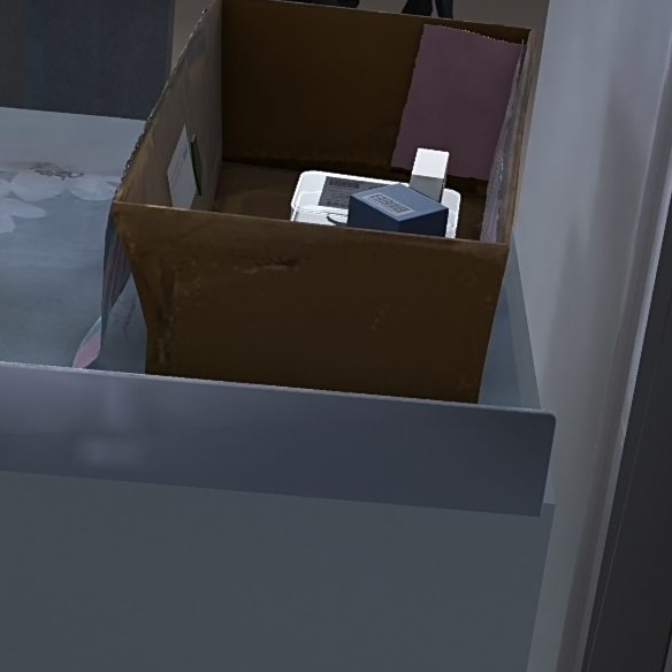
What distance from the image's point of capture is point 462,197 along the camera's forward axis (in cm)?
111.4

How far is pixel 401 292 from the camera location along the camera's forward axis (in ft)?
2.696

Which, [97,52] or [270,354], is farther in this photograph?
[97,52]

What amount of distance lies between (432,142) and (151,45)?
438 mm

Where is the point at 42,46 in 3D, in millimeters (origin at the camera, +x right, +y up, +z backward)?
(-218, 215, -1439)

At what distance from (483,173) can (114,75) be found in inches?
18.42

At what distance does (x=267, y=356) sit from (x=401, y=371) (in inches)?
2.31

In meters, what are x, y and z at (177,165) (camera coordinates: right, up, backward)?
(-0.077, 0.083, -0.940)

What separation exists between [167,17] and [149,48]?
2.8 cm

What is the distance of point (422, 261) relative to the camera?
0.812m

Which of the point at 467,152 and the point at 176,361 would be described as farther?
the point at 467,152

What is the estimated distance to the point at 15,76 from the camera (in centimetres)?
146.9

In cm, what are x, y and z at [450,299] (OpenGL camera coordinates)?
(4.9, 1.5, -82.2)

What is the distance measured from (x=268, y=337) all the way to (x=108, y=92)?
686 millimetres

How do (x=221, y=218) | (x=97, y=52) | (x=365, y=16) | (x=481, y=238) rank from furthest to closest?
(x=97, y=52)
(x=365, y=16)
(x=481, y=238)
(x=221, y=218)

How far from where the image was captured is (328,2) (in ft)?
4.554

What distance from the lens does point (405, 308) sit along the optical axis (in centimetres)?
82.6

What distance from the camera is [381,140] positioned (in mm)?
1116

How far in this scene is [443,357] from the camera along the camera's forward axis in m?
0.838

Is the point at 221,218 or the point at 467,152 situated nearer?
the point at 221,218

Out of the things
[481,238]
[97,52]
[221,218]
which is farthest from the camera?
[97,52]

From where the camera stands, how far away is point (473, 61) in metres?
1.095

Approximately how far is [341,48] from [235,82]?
0.064m
